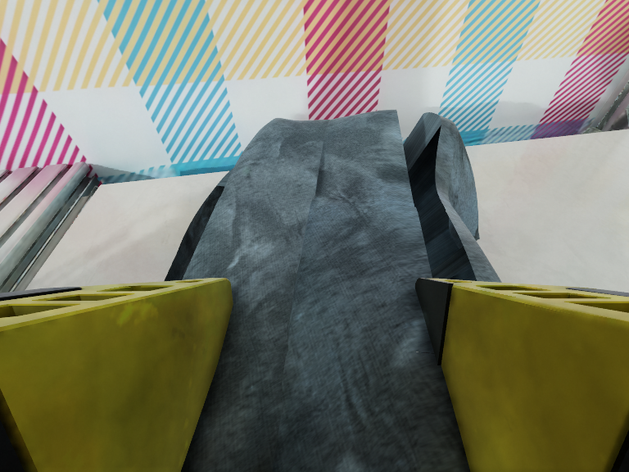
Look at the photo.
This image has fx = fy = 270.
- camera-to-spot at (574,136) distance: 32.8 cm
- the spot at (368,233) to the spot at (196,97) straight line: 28.9 cm
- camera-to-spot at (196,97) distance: 30.1 cm
